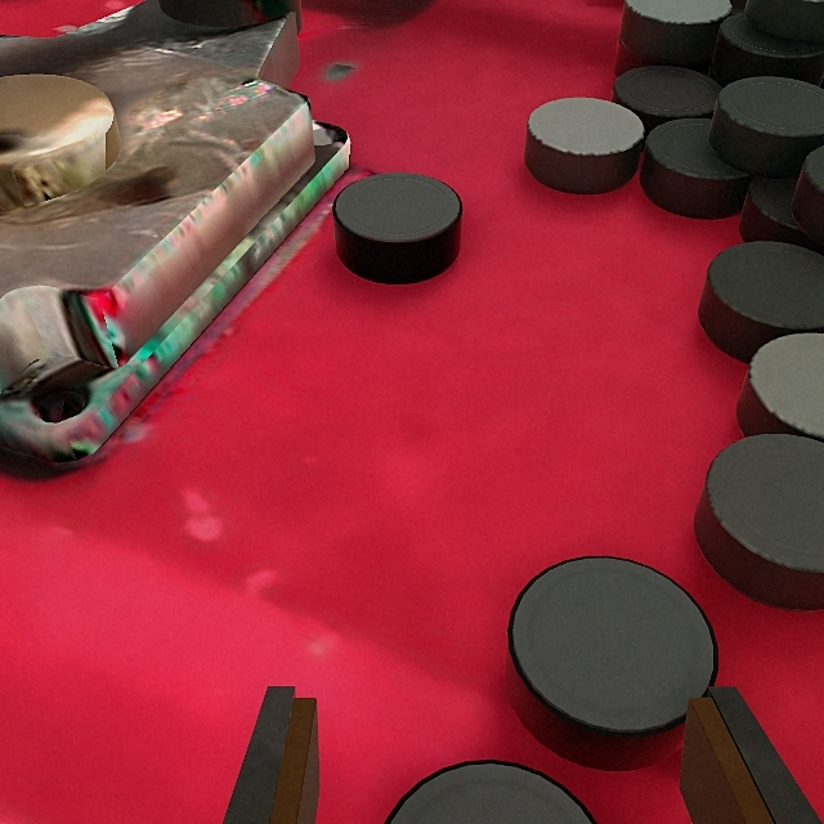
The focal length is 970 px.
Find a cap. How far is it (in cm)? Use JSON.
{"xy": [610, 153], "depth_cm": 27.7}
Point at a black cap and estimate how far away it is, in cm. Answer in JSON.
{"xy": [413, 223], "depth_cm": 25.1}
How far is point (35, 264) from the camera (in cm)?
21.1
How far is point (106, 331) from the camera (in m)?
0.209
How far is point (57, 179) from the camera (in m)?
0.227
